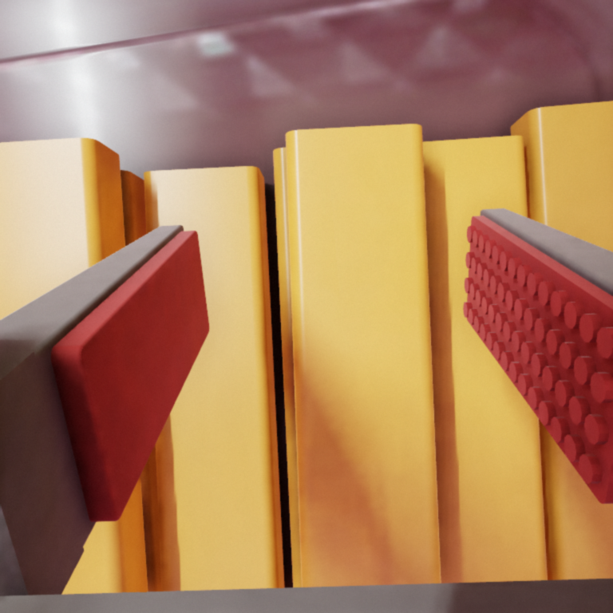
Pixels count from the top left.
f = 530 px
1. Point column 229, row 73 — how far ahead of the fingertips along the approach axis?
A) 7.1 cm B) 15.4 cm C) 3.3 cm D) 33.2 cm
A
2. Is point column 315, row 338 positioned less than 1 cm from the arm's fingertips?
A) Yes B) No
B
3. For alignment with point column 21, row 142, would you move the gripper left or right?
A) right B) left
B
4. to point at point column 229, row 73 how must the gripper move in left right and up down
A) 3.0 cm right / 4.2 cm up B) 3.0 cm left / 4.2 cm down C) 3.0 cm right / 4.2 cm down D) 3.0 cm left / 4.2 cm up
D
5. How far must the end effector move forward until its tips are level with point column 21, row 142?
A) 2.4 cm B) 3.7 cm
A
